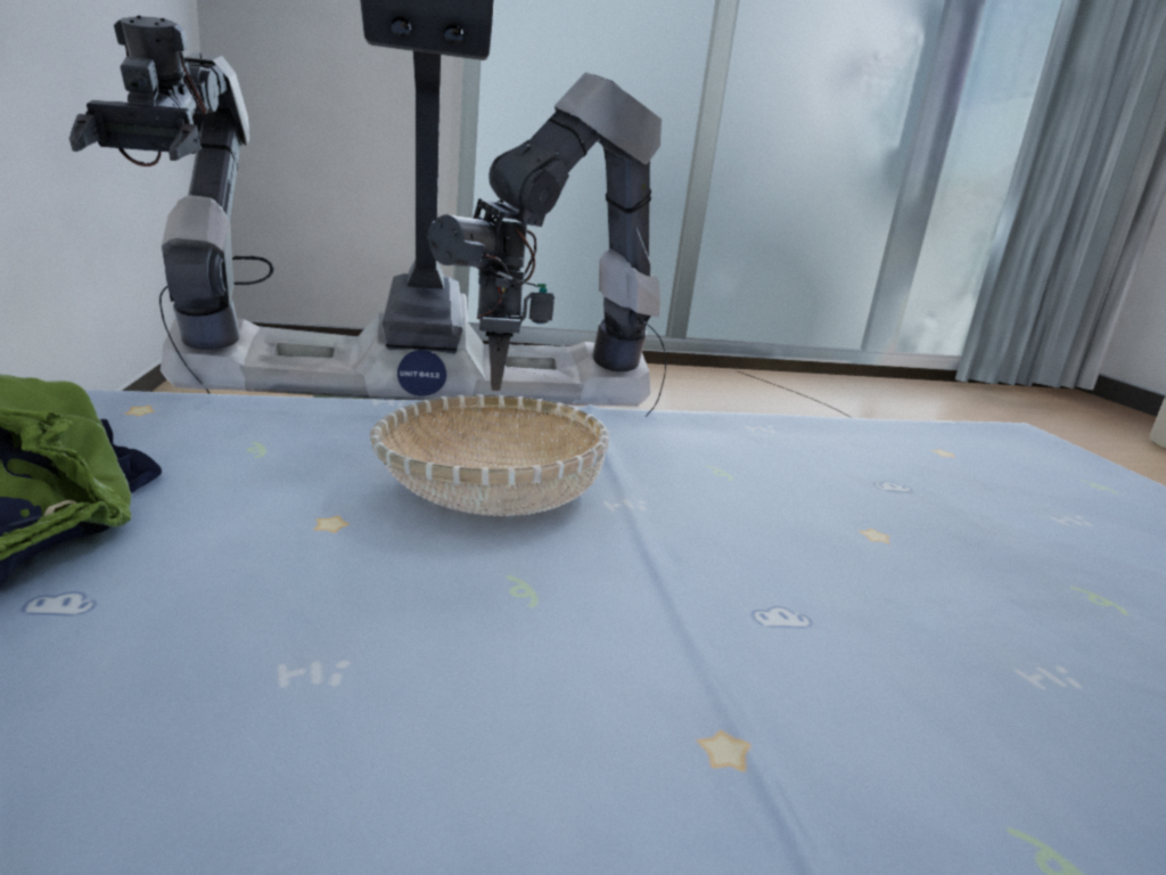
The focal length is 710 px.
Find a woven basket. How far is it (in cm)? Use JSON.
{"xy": [566, 473], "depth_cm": 74.2}
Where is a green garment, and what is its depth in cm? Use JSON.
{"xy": [74, 431], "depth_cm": 71.0}
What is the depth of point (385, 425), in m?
0.828
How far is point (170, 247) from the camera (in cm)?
103.0
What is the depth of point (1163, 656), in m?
0.663
